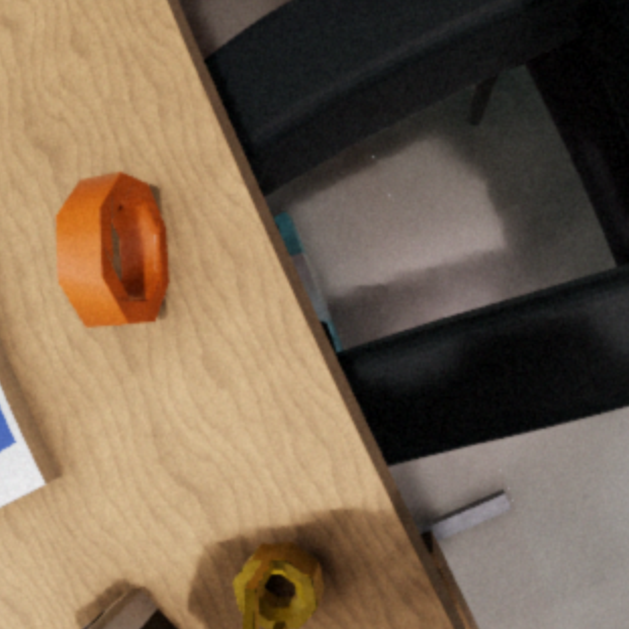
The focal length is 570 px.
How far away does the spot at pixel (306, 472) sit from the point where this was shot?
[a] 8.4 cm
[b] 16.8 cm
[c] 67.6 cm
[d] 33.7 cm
[b] 16.8 cm
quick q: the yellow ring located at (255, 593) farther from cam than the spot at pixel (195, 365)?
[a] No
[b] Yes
[a] No
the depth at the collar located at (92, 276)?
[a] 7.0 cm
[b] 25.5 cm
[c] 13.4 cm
[c] 13.4 cm
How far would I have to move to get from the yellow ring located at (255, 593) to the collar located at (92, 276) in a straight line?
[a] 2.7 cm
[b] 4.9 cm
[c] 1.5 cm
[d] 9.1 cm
[d] 9.1 cm
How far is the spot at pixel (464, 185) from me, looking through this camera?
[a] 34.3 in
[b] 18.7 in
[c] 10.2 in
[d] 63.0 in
[a] 34.3 in
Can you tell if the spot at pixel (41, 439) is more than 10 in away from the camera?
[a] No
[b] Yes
[a] No
